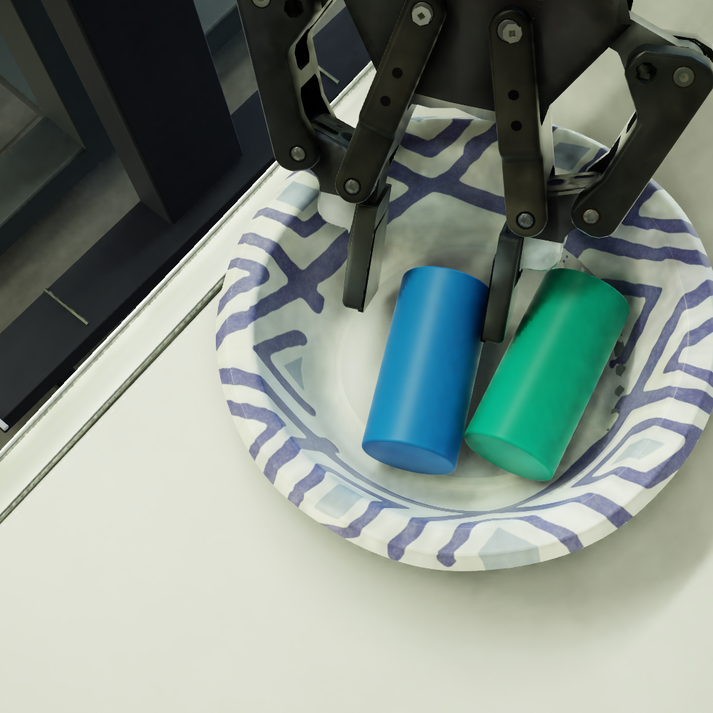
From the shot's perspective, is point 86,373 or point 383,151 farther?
point 86,373

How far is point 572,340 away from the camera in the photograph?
0.40 m

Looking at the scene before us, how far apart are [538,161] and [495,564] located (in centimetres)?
11.6

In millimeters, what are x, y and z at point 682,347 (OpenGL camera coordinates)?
(98, 3, -390)

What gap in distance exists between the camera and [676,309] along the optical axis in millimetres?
398

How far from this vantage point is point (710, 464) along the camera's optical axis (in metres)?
0.41

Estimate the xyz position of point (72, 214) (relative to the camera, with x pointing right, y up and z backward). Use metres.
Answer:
(-0.321, 0.161, -1.454)

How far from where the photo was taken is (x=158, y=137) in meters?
1.19

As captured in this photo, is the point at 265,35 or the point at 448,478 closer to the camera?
the point at 265,35

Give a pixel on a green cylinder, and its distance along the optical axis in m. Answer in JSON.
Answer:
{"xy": [578, 306], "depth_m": 0.402}

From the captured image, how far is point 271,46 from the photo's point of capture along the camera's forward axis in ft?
1.24

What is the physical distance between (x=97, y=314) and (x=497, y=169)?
0.92m

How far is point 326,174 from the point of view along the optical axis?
398 millimetres

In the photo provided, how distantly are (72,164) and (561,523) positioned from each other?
1.12m

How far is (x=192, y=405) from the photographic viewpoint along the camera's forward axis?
43.4cm

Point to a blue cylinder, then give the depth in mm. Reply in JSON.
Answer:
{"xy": [440, 371], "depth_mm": 398}

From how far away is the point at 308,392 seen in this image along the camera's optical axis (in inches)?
16.74

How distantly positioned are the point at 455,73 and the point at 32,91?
1.08 metres

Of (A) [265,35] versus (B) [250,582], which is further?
(B) [250,582]
